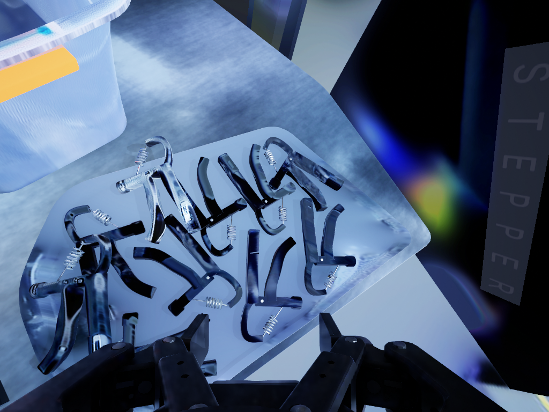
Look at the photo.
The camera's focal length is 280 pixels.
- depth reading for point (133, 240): 382 mm
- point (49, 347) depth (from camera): 316 mm
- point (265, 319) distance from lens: 395 mm
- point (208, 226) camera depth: 414 mm
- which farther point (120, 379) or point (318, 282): Point (318, 282)
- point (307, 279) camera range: 414 mm
